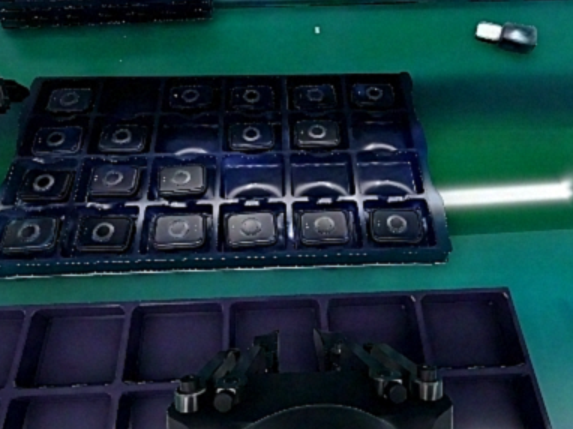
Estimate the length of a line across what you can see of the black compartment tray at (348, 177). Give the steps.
Actual span ≈ 45.1 cm
Edges: (4, 178), (427, 164)
Span in pixels = √((427 − 4)² + (178 − 164)²) = 423 px
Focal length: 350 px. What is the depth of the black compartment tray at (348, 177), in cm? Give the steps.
Depth = focal length × actual span ÷ span in pixels = 350 × 45.1 ÷ 423 = 37.3 cm
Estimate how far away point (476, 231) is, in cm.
37.1
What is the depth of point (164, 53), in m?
0.473
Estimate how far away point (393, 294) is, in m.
0.268
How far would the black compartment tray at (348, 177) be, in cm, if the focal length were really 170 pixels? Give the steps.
Depth = focal length × actual span ÷ span in pixels = 170 × 45.1 ÷ 423 = 18.1 cm
